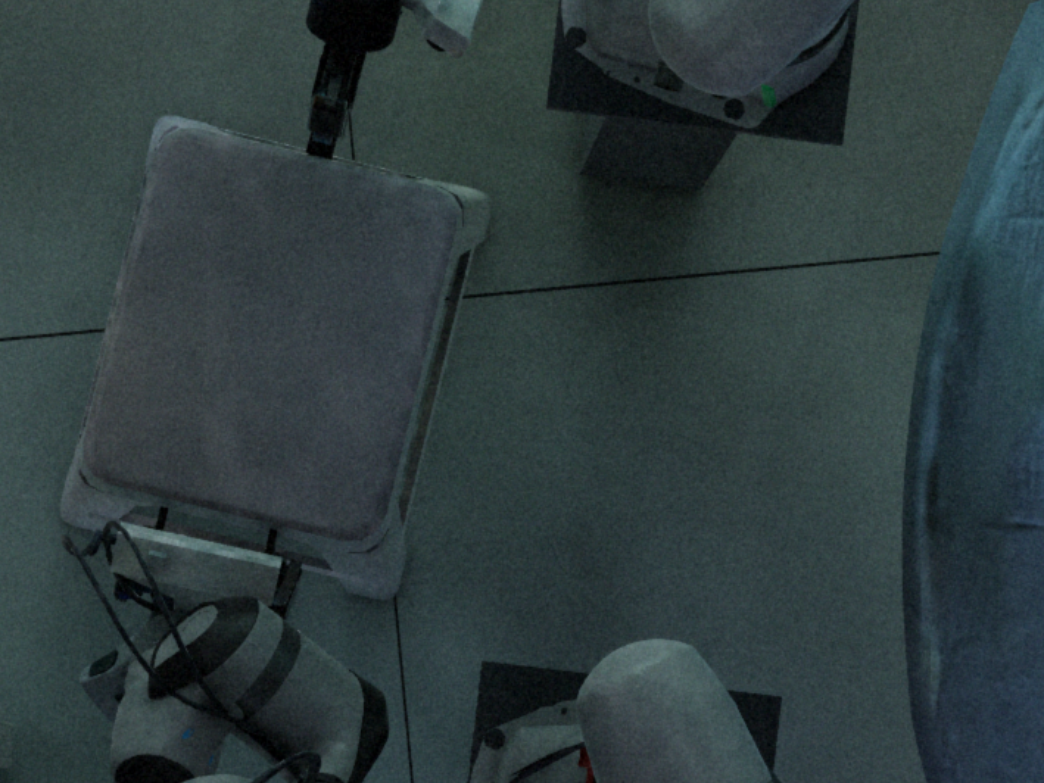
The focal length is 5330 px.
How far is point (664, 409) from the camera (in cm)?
481.4
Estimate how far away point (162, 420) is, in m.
4.369
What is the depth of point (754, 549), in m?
4.806
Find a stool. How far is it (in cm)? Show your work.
Location: (345, 283)
Opposite edges: (234, 525), (324, 157)
Apparent size = √((324 - 234)² + (525 - 157)²) = 379 px
Real size ≈ 31.1 cm
Distance from the camera = focal length × real size / apparent size = 5330 × 31.1 / 379 = 437.4 cm
